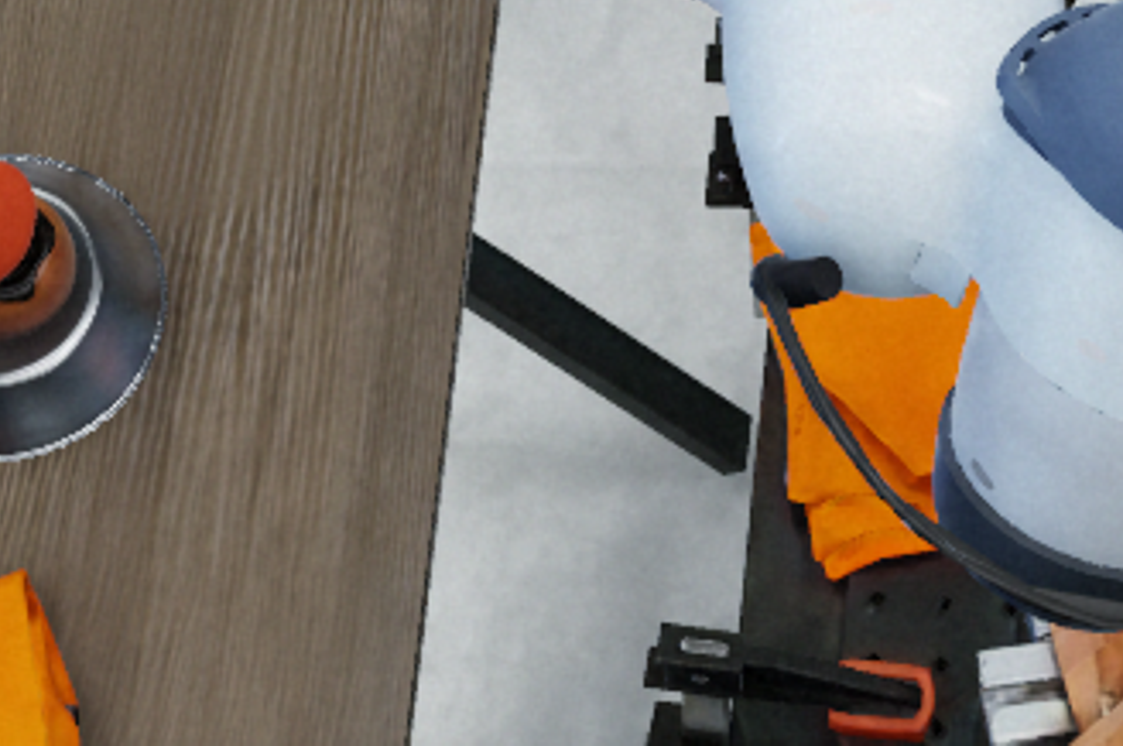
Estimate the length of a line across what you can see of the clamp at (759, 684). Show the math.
Real span ≈ 10.9 cm
Edges: (644, 684), (933, 684)
Apparent span = 933 − 644 = 289 px
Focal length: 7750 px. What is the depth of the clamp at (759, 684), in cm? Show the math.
Depth = focal length × real span / apparent span = 7750 × 10.9 / 289 = 292.3 cm
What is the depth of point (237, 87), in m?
3.143
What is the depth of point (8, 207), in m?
3.029
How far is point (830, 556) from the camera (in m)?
2.956
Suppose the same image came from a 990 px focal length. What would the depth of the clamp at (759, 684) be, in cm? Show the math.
Depth = focal length × real span / apparent span = 990 × 10.9 / 289 = 37.3 cm
